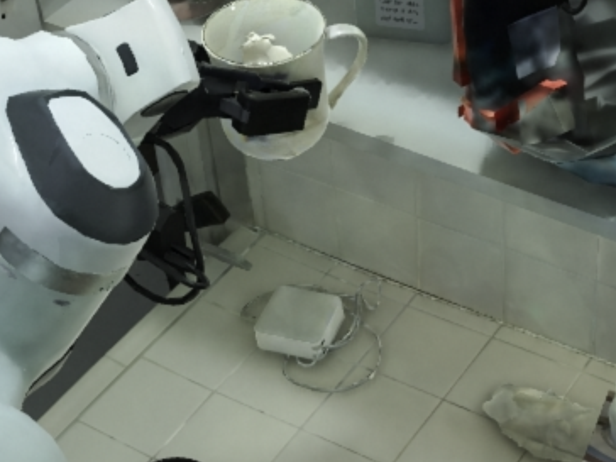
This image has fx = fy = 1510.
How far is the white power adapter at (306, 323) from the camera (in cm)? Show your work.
Physical span ≈ 8.8 cm
Opposite edges: (261, 314), (338, 330)
Apparent span = √((338 - 261)² + (330 - 314)²) = 79 px
Depth = focal length · physical span / apparent span = 1510 · 8.8 / 79 = 168.2 cm
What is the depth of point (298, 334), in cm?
167.2
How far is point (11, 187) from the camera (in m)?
0.844
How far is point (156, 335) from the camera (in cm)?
173.3
